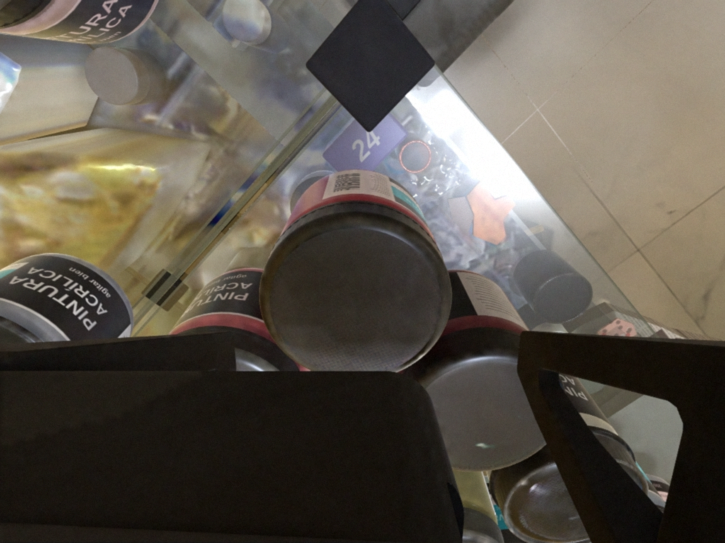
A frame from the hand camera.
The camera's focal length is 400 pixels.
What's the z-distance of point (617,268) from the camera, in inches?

around 51.2 inches

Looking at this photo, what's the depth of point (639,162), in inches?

around 45.5 inches

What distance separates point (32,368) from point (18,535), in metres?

around 0.033 metres

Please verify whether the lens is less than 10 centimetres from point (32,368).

yes

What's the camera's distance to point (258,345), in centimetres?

around 15.9 centimetres

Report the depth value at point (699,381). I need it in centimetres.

around 6.2 centimetres

